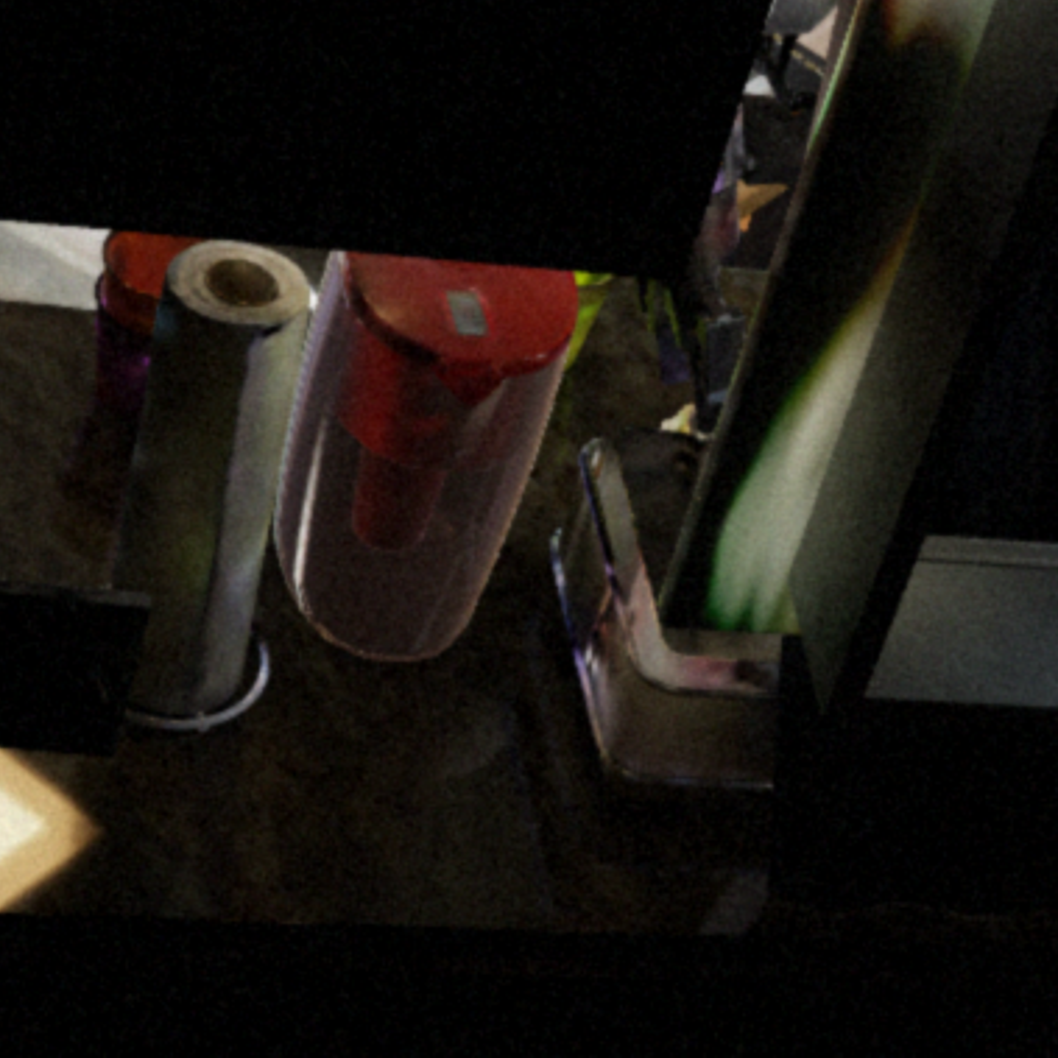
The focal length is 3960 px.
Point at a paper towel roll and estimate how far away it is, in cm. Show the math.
Position in the image: (244, 302)
Opposite edges: (131, 464), (276, 490)
Span in pixels = √((276 - 131)² + (490 - 464)²) = 147 px
Physical span ≈ 8.3 cm
Depth = focal length · physical span / span in pixels = 3960 · 8.3 / 147 = 223.6 cm
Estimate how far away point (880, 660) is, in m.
2.063
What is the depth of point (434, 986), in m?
2.303
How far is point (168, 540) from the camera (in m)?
2.259
